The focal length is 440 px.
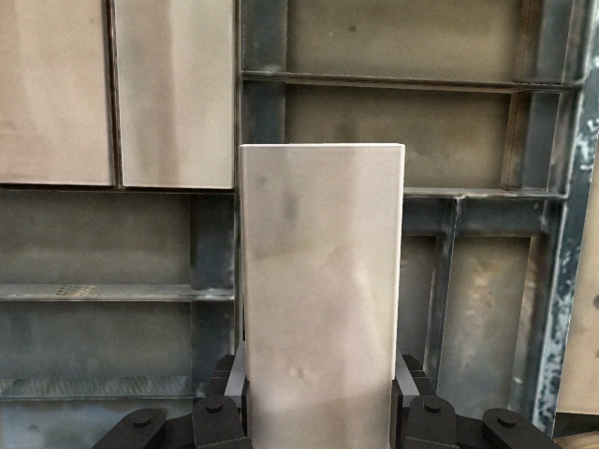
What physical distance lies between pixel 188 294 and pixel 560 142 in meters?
0.18

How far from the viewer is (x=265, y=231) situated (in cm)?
12.7

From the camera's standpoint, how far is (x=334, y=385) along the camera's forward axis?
138 mm

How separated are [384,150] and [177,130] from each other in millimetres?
94

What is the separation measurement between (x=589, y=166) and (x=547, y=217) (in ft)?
0.09

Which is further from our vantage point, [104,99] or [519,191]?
[519,191]

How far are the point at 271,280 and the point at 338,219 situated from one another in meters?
0.03

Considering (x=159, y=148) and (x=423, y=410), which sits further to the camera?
(x=159, y=148)

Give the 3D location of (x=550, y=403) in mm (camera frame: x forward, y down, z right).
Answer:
(212, 86, 121)

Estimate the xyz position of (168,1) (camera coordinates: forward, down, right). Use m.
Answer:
(0.169, -0.085, -0.050)

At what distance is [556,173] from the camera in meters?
0.20

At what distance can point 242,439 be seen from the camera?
4.07 inches

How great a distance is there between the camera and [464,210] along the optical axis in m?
0.20

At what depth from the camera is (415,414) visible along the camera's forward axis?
0.393ft

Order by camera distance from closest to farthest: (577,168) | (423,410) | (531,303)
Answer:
(423,410) → (577,168) → (531,303)

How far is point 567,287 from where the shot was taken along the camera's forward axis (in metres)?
0.20

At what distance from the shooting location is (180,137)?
17.9 centimetres
